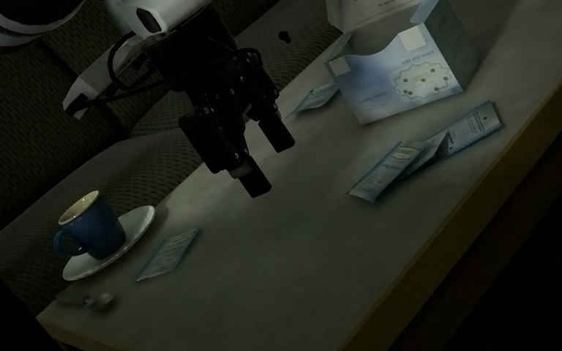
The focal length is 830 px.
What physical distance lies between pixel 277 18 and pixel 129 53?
1041 millimetres

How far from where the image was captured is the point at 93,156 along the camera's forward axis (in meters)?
1.67

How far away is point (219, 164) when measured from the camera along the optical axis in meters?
0.73

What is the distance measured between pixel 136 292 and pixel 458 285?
0.38 meters

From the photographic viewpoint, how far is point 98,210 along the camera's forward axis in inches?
39.42

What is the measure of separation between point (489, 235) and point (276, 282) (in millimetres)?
183

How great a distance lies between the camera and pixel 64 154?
1622 millimetres

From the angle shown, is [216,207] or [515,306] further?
[515,306]

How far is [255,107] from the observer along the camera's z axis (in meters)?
0.81

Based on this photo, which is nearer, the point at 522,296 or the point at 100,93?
the point at 100,93

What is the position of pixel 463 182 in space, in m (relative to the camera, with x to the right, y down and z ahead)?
(0.148, 0.006, 0.671)

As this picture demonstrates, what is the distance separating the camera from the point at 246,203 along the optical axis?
919mm

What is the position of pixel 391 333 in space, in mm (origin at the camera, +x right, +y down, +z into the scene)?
(80, 115, 600)

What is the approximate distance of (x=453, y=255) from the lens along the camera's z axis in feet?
2.09

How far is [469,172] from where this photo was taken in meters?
0.68

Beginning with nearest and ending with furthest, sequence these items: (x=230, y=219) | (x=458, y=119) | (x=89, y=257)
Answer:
(x=458, y=119), (x=230, y=219), (x=89, y=257)

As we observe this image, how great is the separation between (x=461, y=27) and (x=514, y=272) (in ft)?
2.00
